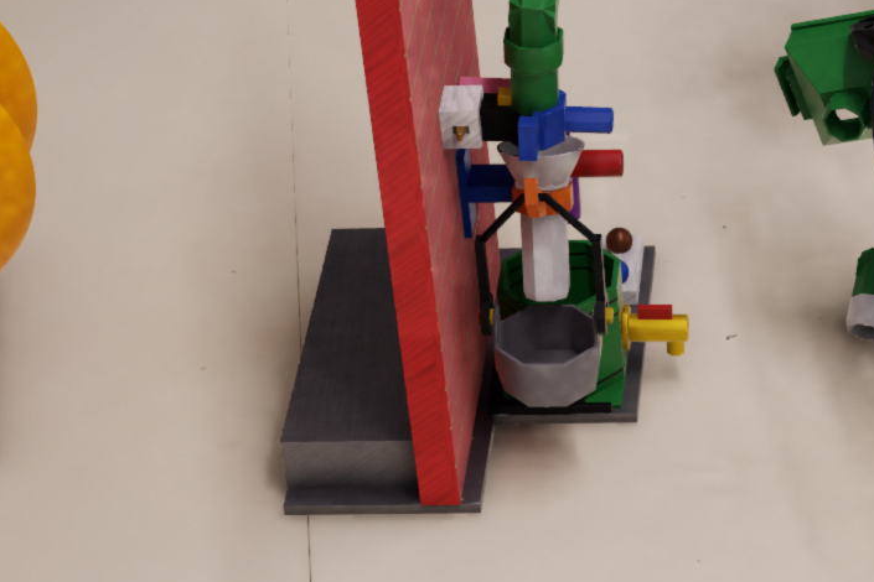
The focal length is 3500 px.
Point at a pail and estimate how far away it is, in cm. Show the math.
Location: (553, 351)
Edges: (494, 356), (601, 355)
Size in the image = √((601 - 494)² + (356 - 355)²) = 107 px
Physical size ≈ 5.3 cm
Distance = focal length · physical size / size in the image = 3500 · 5.3 / 107 = 173.4 cm
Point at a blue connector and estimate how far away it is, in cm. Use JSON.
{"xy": [543, 131], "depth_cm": 170.4}
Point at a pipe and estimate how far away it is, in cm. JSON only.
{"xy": [525, 62], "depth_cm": 168.3}
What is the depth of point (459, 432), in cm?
175.6
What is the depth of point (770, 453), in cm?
178.5
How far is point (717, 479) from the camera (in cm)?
177.0
